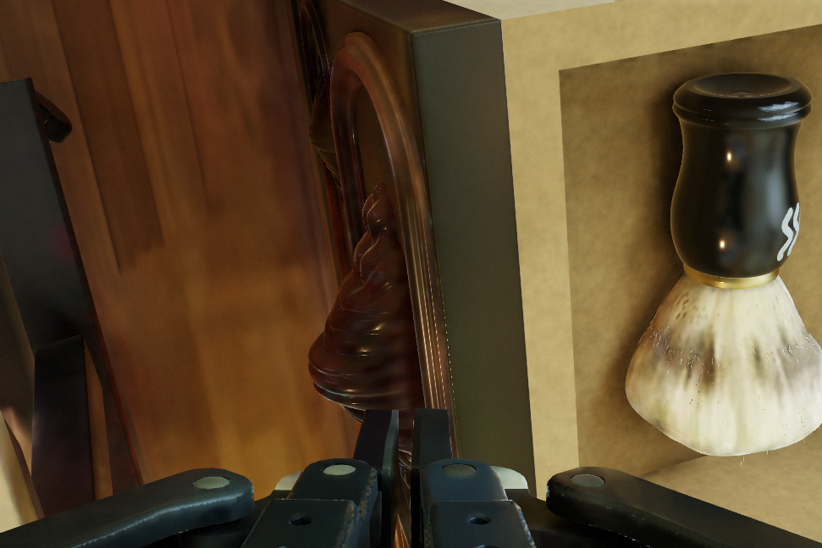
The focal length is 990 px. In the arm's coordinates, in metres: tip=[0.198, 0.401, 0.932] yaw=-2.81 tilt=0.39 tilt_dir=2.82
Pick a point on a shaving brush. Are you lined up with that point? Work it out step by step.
Shaving brush: at (692, 387)
Going straight down, the gripper lands: above the picture
Offset right in the picture ≈ 0.102 m
Offset up in the picture ≈ -0.030 m
Picture right, in the arm's axes = (cos(yaw), sin(yaw)) = (cos(-2.81), sin(-2.81)) = (-0.946, -0.326)
Picture up, in the arm's axes = (-sin(yaw), cos(yaw)) = (0.326, -0.946)
Move = offset right * picture right + offset up * picture up = 0.102 * (-0.946, -0.326) + (-0.030) * (0.326, -0.946) = (-0.106, -0.005) m
Goal = tip + move = (0.198, 0.401) + (-0.106, -0.005) = (0.092, 0.396) m
Distance to move = sqrt((-0.106)^2 + (-0.005)^2) = 0.106 m
Lined up (within 0.02 m)? 0.106 >= 0.02, so no
